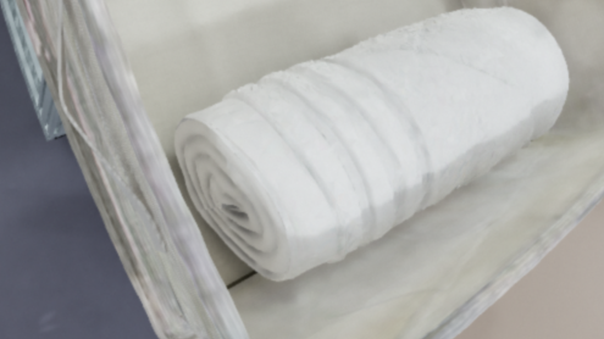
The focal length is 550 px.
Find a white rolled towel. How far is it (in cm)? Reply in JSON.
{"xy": [282, 144], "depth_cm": 19.1}
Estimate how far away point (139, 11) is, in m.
0.25
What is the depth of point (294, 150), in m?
0.19
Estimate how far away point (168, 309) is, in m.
0.24
